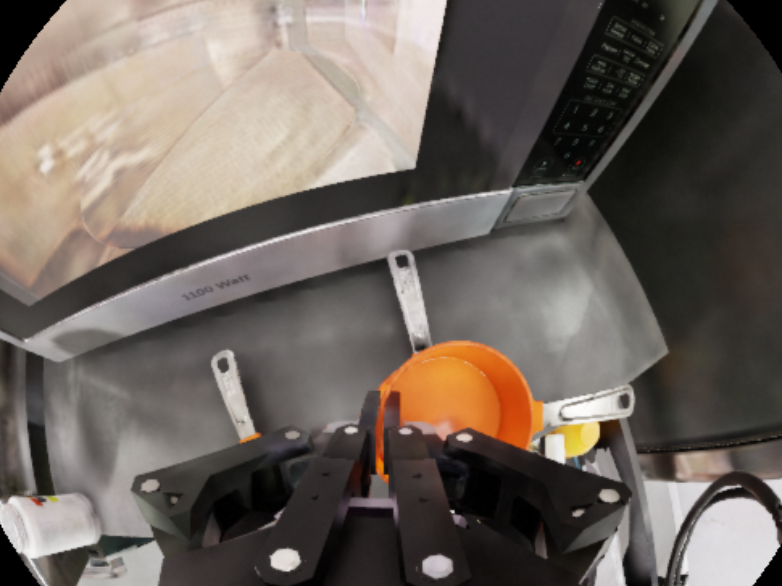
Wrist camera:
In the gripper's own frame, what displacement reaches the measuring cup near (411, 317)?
1.6 cm to the right, 3.6 cm up, 6.3 cm forward
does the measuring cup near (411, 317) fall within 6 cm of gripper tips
no
